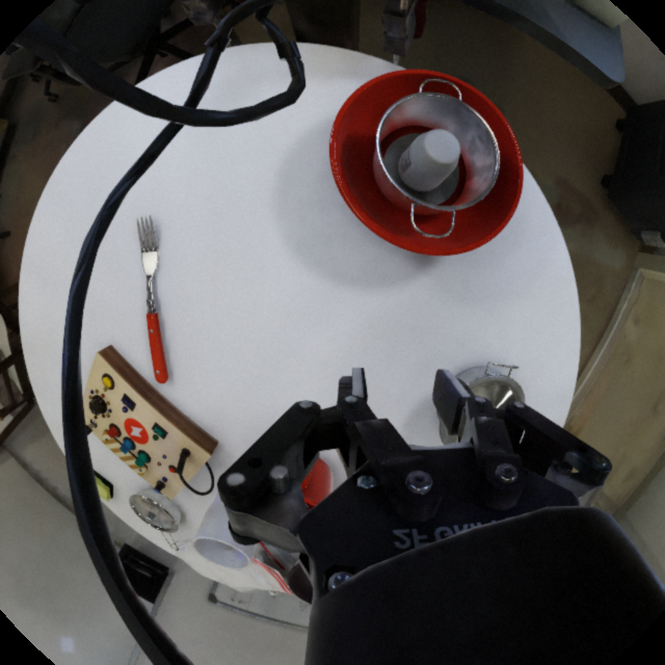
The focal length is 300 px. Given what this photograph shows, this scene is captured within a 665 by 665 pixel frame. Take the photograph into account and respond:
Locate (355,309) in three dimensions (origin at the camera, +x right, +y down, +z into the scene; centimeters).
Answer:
(2.3, -2.3, 28.6)

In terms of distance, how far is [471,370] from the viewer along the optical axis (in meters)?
0.287

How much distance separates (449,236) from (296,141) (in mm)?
166

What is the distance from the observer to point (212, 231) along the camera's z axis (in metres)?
0.270

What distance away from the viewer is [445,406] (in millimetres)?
143

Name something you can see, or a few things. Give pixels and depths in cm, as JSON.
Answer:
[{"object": "wooden switch board toy", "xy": [167, 457], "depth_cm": 32.6}, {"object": "fork", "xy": [150, 265], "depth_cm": 28.0}, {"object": "lid", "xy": [138, 506], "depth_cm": 37.4}, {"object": "open silver pot", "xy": [477, 370], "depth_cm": 28.3}, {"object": "grey container", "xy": [431, 154], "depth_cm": 17.0}]

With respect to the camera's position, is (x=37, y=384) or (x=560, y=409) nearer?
(x=560, y=409)

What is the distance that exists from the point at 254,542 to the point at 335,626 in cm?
5.3

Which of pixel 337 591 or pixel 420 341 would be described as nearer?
pixel 337 591

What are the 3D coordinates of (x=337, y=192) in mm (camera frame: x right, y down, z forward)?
(4, -129, 255)

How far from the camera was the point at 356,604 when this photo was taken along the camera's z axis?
0.032m

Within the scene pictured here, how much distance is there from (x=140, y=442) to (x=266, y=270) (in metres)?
0.286

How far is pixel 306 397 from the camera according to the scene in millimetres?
318

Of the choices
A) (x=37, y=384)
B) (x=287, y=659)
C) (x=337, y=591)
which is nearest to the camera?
(x=337, y=591)

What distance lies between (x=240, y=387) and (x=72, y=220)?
323 millimetres

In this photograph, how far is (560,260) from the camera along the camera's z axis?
25.6cm

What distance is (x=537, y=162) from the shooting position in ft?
2.701

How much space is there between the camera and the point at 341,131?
195 mm
